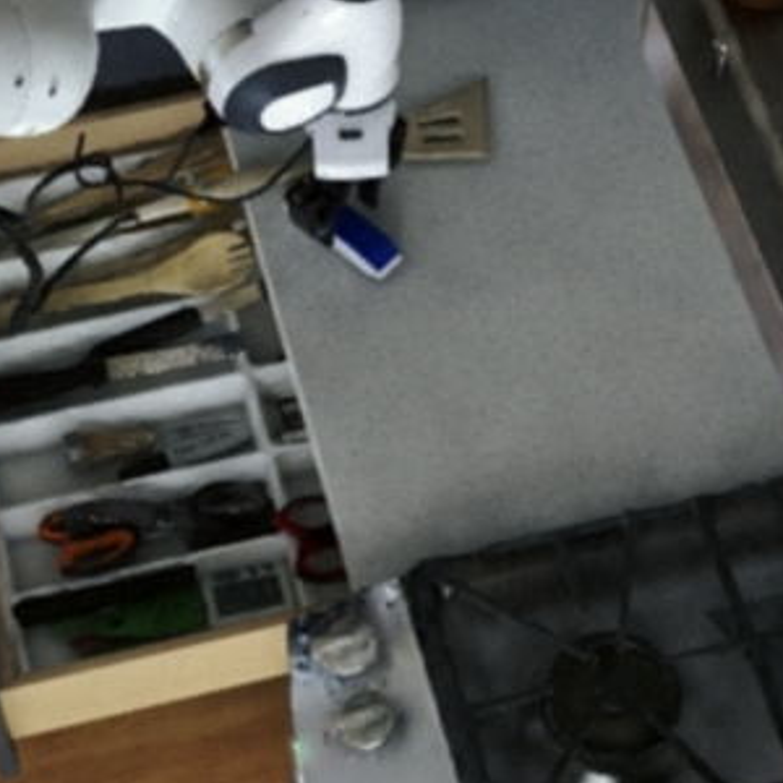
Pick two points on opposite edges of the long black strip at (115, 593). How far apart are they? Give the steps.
Real span ≈ 17.2 cm
Edge pixels: (16, 616), (195, 576)
Apparent span = √((195 - 16)² + (616 - 576)²) = 183 px
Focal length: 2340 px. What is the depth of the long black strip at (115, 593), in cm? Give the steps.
Distance from the camera = focal length × real span / apparent span = 2340 × 17.2 / 183 = 219.9 cm
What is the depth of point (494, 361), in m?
2.183
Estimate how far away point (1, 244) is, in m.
2.440
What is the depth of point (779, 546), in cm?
209.8
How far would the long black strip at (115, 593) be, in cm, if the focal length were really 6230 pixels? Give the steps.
Distance from the camera = focal length × real span / apparent span = 6230 × 17.2 / 183 = 585.6 cm
